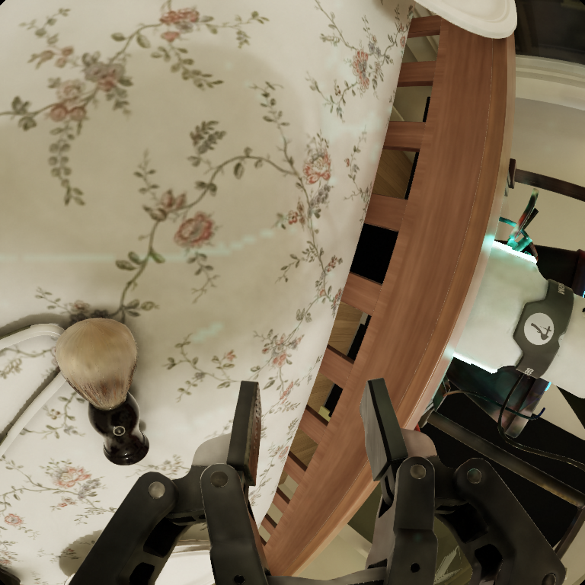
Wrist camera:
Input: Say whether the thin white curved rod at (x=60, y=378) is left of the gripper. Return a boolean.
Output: true
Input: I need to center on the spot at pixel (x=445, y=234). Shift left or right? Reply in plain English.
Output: Right, no doubt.
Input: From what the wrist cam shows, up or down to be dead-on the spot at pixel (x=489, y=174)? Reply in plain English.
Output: The answer is up.
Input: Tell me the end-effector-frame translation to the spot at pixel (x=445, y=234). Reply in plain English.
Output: You'd move 14.5 cm right, 1.6 cm up and 16.8 cm forward.
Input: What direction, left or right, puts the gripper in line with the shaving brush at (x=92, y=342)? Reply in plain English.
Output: Going by the photo, left.
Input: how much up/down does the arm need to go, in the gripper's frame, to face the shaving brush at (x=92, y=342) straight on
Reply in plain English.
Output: A correction of 0.7 cm up.
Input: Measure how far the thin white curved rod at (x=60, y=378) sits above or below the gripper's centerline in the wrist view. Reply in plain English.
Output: Shift 2.1 cm down to line up.
